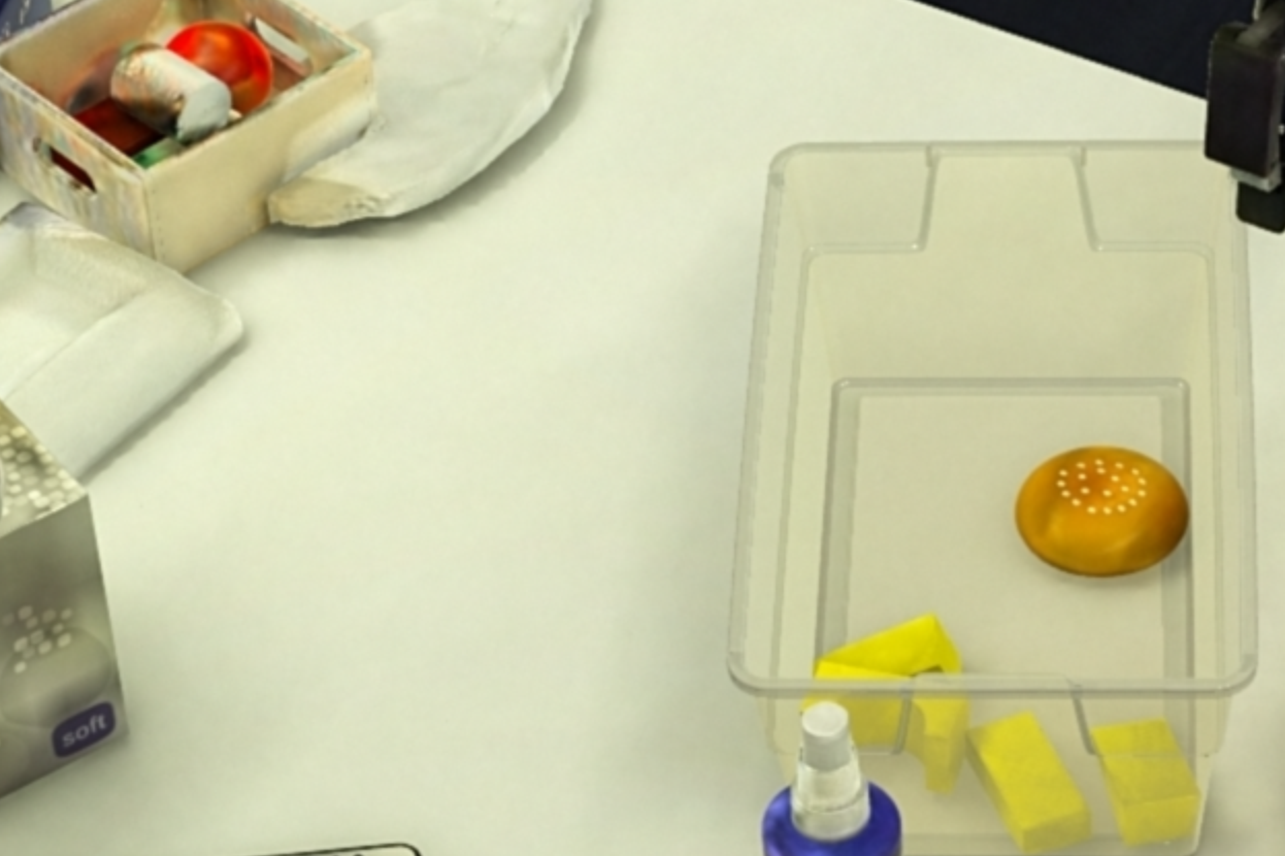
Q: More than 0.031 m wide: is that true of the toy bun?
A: yep
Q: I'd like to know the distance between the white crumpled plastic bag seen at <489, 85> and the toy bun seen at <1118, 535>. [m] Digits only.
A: 0.4
